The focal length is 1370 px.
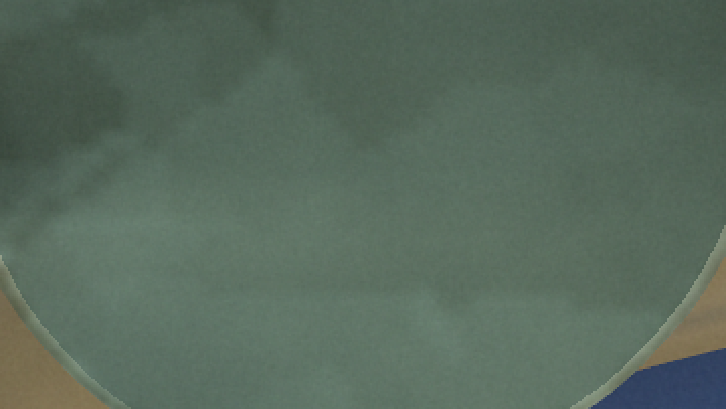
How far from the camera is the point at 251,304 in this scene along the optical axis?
0.10 metres

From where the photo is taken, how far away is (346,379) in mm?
105

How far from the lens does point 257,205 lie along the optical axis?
0.326 feet

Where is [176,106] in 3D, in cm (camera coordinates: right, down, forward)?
(-1.3, -0.7, 9.6)

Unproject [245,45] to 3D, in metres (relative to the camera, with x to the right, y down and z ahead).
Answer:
(-0.008, -0.011, 0.095)

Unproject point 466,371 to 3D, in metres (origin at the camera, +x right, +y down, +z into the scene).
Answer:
(0.008, 0.013, 0.105)

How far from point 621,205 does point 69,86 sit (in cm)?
4.1

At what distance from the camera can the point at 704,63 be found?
0.10m

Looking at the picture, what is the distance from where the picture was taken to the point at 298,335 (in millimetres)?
104

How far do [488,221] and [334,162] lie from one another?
0.01 meters

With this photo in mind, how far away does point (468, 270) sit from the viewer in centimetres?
10.2

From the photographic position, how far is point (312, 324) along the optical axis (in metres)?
0.10

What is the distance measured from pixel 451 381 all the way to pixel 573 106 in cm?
2.4

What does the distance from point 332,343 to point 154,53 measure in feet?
0.09

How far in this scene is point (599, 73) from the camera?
9.6 centimetres

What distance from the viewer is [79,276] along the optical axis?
10.1 centimetres
